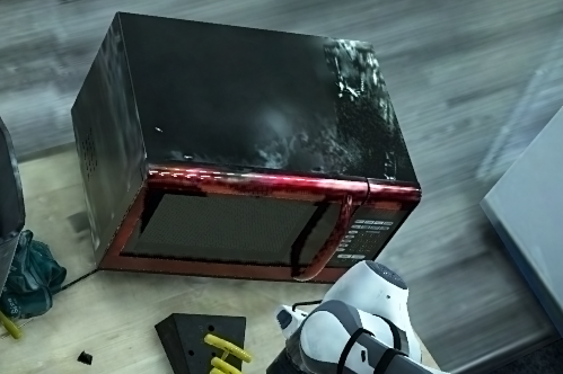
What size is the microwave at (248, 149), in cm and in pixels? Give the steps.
Actual size ~ 56.2 cm
Edge pixels: (75, 138), (411, 161)
Size in the image = sqrt((411 - 75)**2 + (161 - 138)**2) = 337 px
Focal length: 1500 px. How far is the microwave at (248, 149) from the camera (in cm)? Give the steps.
Depth = focal length * actual size / size in the image = 1500 * 56.2 / 337 = 250.1 cm
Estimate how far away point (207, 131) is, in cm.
234.8
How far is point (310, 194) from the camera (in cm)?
236.3
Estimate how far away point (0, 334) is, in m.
2.325
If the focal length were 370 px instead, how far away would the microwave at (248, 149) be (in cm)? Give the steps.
Depth = focal length * actual size / size in the image = 370 * 56.2 / 337 = 61.7 cm
